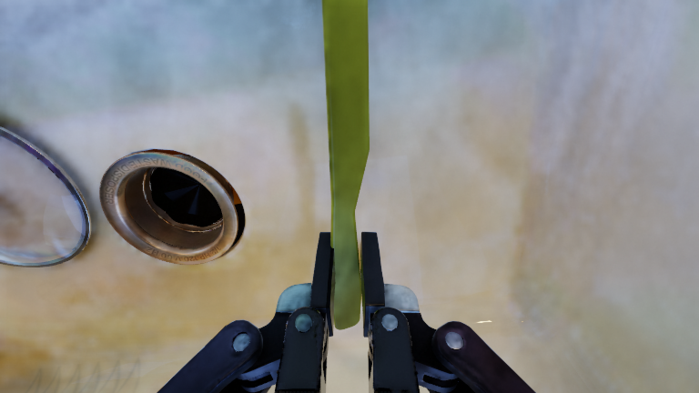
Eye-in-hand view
From this vantage point, how far off is the sink drain located at [198, 224]?
Answer:
29.2 cm
Give the horizontal offset in the image from the fingertips to the sink drain located at [198, 224].
Answer:
15.8 cm left
